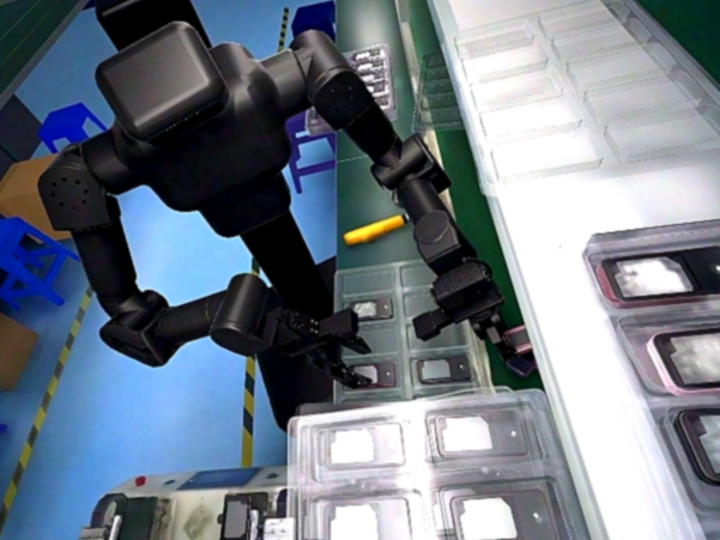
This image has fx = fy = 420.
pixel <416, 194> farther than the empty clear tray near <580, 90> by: 20 cm
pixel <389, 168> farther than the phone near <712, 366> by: 54 cm
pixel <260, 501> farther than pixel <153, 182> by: 12 cm
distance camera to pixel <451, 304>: 75 cm
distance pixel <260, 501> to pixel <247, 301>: 40 cm
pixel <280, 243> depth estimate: 115 cm
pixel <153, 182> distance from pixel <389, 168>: 48 cm
